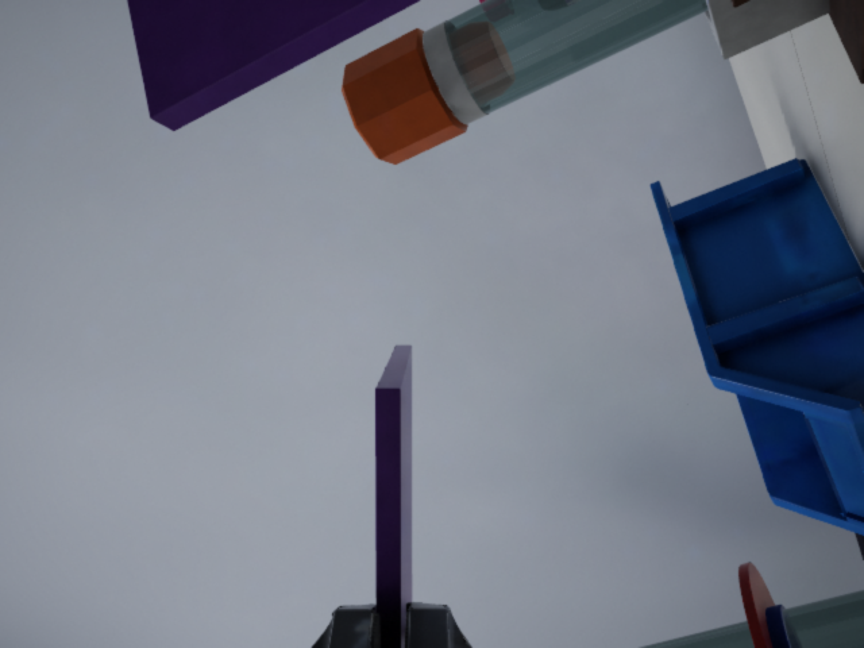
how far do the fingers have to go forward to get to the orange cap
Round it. 3 centimeters along the approach axis.
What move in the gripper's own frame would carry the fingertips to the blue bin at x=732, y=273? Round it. It's 15 centimeters right, 5 centimeters up and 26 centimeters forward.
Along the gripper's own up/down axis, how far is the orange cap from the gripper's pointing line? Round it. Target offset 11 centimeters up.
